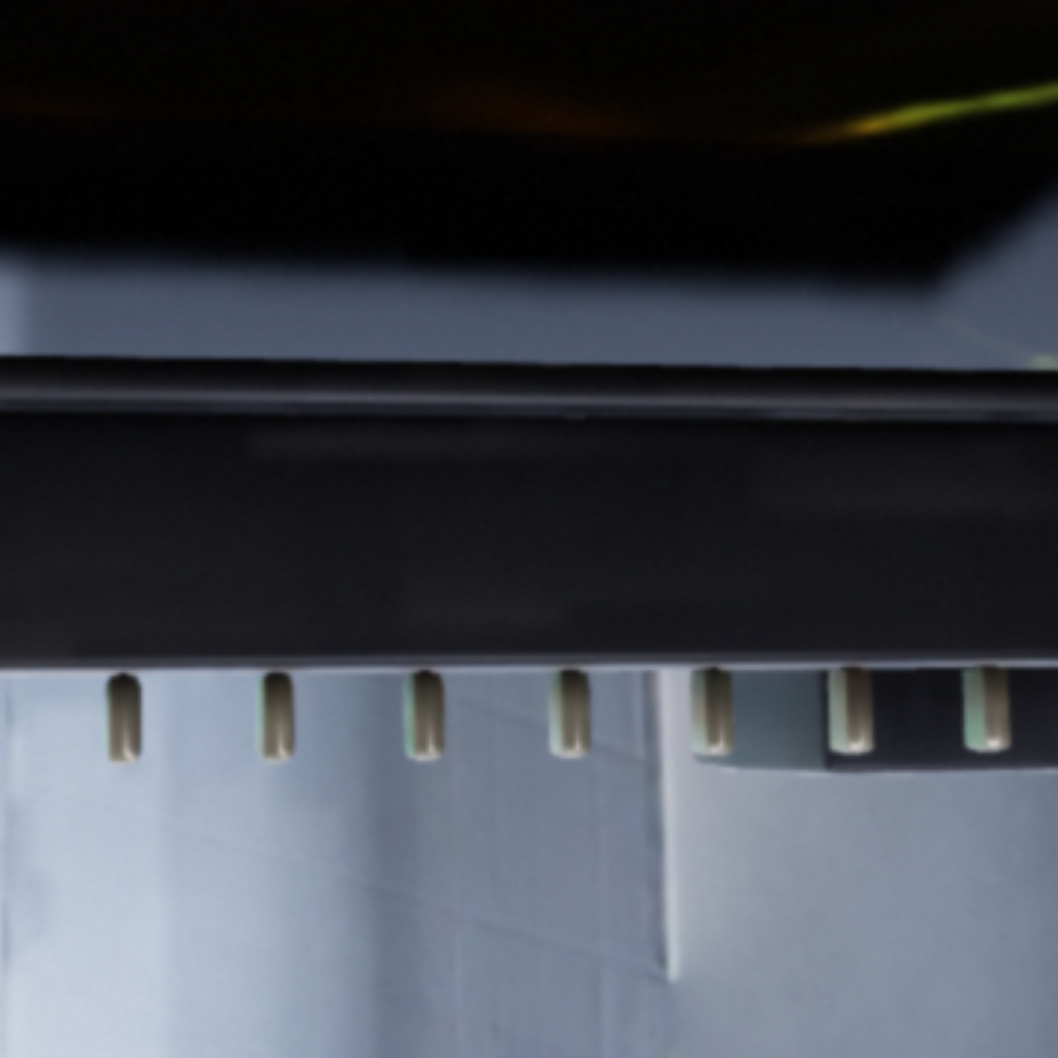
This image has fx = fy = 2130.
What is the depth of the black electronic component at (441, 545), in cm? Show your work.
True size ~ 1.3 cm
Opposite edges: (438, 757), (444, 361)
Size in the image = sqrt((444 - 438)**2 + (757 - 361)**2) = 396 px
Distance = focal length * true size / size in the image = 2130 * 1.3 / 396 = 7.0 cm
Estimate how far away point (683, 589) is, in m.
0.071
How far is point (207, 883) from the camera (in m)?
1.258
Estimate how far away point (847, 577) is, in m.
0.072
